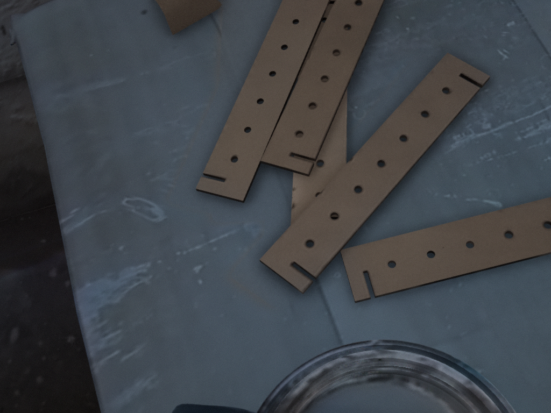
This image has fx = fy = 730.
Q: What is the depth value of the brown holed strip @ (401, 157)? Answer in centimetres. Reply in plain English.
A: The estimated depth of the brown holed strip @ (401, 157) from the camera is 47.2 centimeters.
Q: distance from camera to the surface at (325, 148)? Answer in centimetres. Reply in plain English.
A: Looking through the camera, the surface at (325, 148) is about 48.4 centimeters away.
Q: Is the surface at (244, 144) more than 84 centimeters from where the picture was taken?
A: No
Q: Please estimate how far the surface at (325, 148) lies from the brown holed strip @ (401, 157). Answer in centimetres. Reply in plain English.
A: A string stretched from the surface at (325, 148) to the brown holed strip @ (401, 157) would measure 5.0 centimeters.
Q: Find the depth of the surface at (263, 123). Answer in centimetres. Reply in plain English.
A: In camera coordinates, the surface at (263, 123) has a depth of 49.7 centimeters.
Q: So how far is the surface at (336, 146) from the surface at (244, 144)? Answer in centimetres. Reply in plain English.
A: Measured point to point, the surface at (336, 146) and the surface at (244, 144) are 6.1 centimeters apart.
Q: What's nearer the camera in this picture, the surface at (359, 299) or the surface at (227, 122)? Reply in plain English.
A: Between the surface at (359, 299) and the surface at (227, 122), the one more in the foreground is the surface at (359, 299).
